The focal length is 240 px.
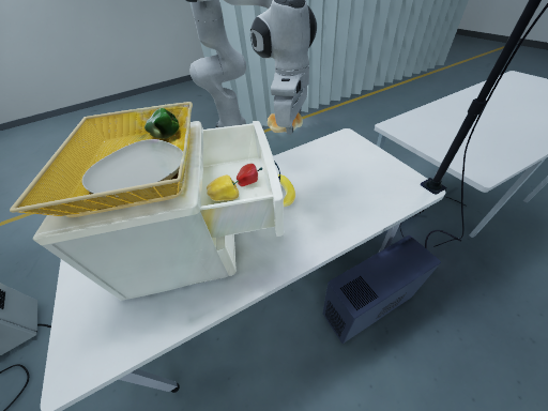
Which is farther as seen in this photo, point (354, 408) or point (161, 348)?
point (354, 408)

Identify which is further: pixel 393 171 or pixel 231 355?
pixel 231 355

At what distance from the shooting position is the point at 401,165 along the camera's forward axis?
104.3 centimetres

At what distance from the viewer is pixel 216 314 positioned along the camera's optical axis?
2.229ft

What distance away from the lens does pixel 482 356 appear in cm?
115.8

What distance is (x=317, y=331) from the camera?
1301mm

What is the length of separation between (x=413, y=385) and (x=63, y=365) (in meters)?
1.370

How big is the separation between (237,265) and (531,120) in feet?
5.221

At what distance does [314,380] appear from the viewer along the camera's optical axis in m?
1.155

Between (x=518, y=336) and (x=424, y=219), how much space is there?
78.7 centimetres

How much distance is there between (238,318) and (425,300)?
1.088 metres

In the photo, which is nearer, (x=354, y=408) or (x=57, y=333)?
(x=57, y=333)

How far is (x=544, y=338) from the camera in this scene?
46.67 inches

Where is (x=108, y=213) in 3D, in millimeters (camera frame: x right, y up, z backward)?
(-368, -18, -526)

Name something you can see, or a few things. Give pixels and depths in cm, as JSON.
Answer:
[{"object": "white drawer cabinet", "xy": [174, 260], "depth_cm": 63.6}, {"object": "green bell pepper", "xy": [160, 120], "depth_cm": 65.3}, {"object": "computer", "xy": [384, 293], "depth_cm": 99.7}, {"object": "yellow bell pepper", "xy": [225, 193], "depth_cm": 72.6}, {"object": "red bell pepper", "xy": [249, 177], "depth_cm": 76.6}]

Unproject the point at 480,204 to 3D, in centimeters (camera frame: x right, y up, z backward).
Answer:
(155.5, 0.4, -178.4)

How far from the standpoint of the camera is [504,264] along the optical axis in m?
1.457

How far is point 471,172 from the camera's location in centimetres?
97.0
